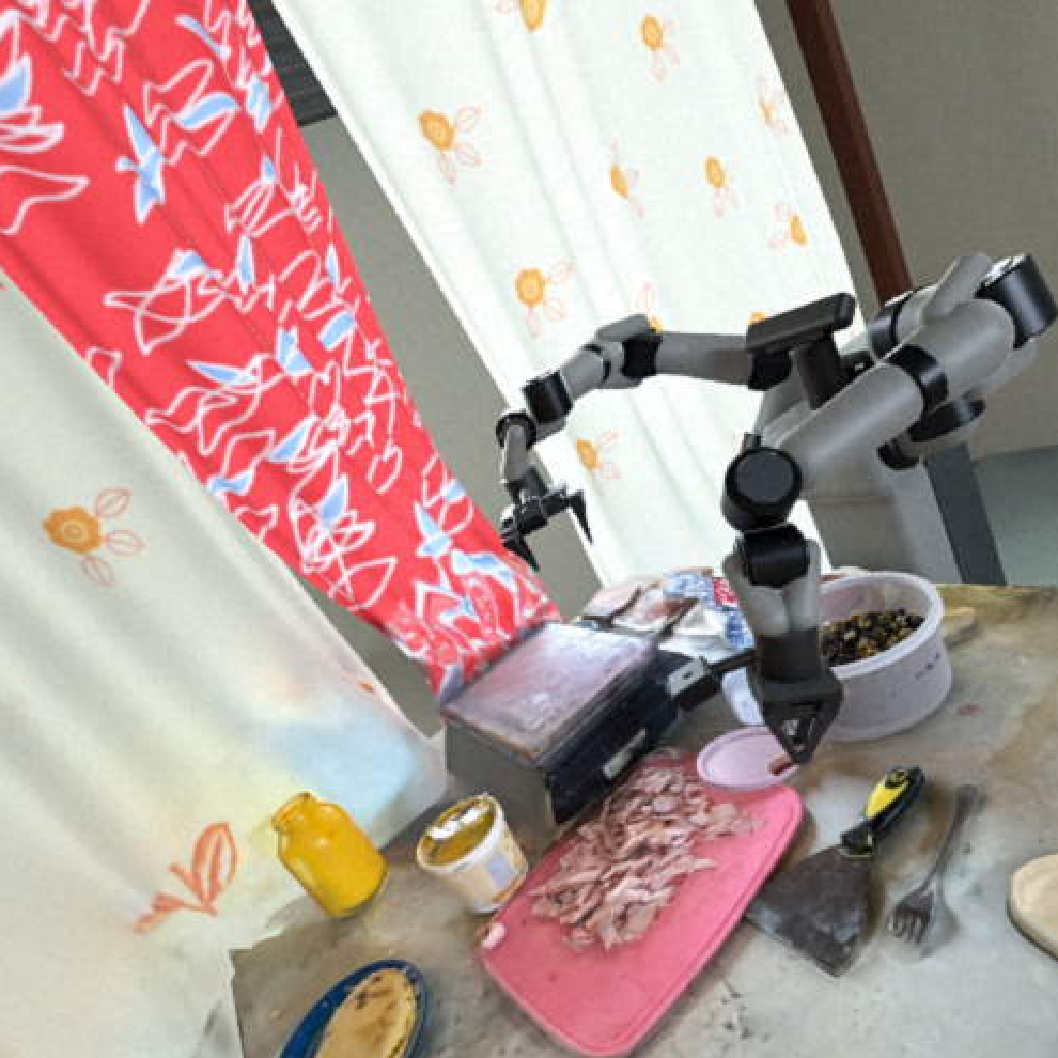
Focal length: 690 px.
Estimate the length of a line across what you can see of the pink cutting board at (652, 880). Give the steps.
Physical size ≈ 30.8 cm
Edge pixels: (532, 1022), (730, 790)
Size in the image = sqrt((730 - 532)^2 + (1022 - 790)^2) = 305 px
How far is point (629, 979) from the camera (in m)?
0.623
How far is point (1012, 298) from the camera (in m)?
0.596
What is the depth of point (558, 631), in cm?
110.9
